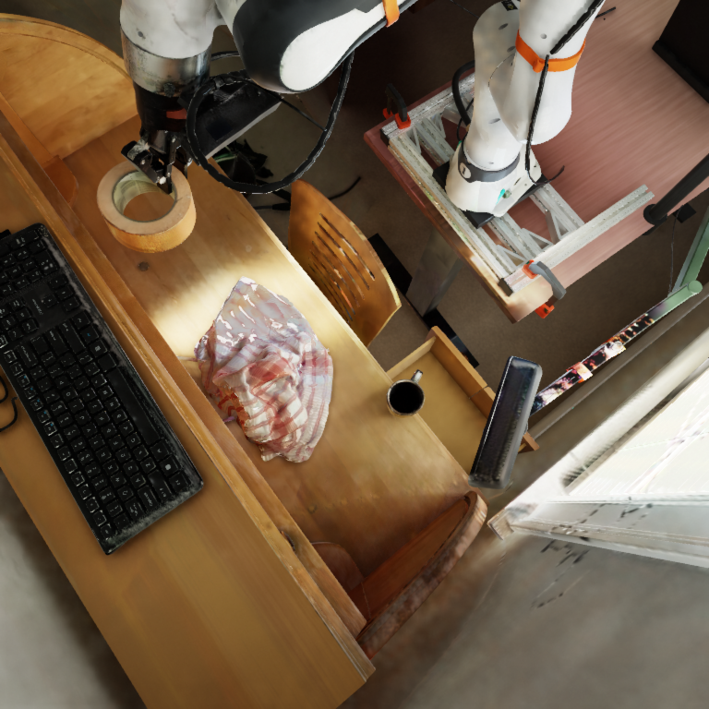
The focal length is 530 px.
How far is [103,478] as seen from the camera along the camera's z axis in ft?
2.123

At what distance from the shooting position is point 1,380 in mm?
695

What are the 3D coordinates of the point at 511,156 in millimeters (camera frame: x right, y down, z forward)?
(311, -391, 1045)

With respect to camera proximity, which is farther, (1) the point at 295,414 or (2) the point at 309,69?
(1) the point at 295,414

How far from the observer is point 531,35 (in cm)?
77.9

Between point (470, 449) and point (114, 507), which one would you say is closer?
point (114, 507)

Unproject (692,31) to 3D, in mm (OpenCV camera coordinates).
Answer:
(808, -771, 1266)

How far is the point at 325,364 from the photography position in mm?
1127

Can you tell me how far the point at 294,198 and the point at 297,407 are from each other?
0.549m

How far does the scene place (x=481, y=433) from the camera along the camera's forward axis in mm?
1274

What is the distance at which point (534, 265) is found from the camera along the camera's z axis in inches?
45.30

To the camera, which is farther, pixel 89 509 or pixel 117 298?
pixel 117 298

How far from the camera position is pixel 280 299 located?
1.178m

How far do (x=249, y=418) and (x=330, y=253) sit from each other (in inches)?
20.22

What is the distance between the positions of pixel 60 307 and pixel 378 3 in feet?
1.771

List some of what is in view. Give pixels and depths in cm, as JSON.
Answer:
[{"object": "black mug", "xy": [404, 398], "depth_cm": 112.3}, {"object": "black keyboard", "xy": [84, 382], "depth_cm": 68.0}]

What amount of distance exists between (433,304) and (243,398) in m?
0.933

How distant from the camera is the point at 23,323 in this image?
69.6 cm
